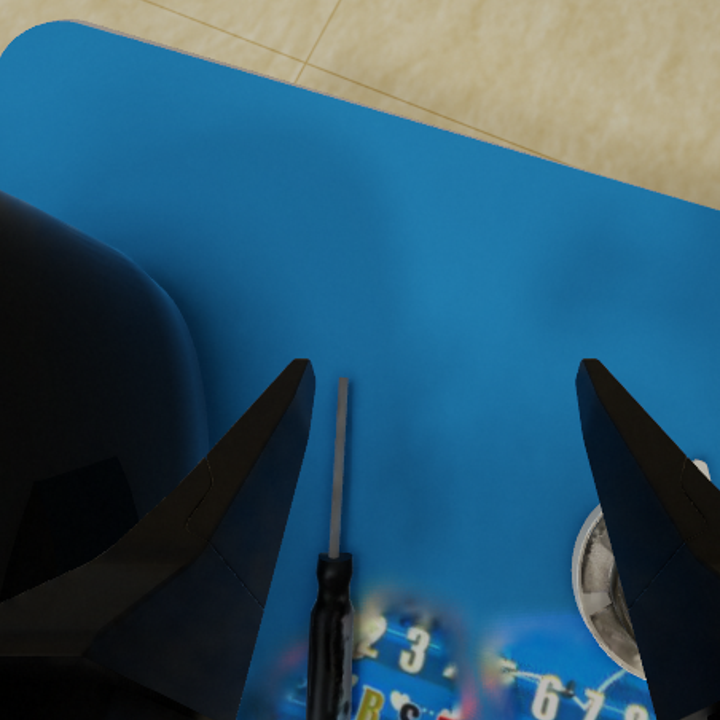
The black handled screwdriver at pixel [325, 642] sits 29.5 cm from the camera.
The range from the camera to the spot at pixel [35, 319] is 19.4 cm.
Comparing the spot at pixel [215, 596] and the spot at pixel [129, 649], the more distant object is the spot at pixel [215, 596].
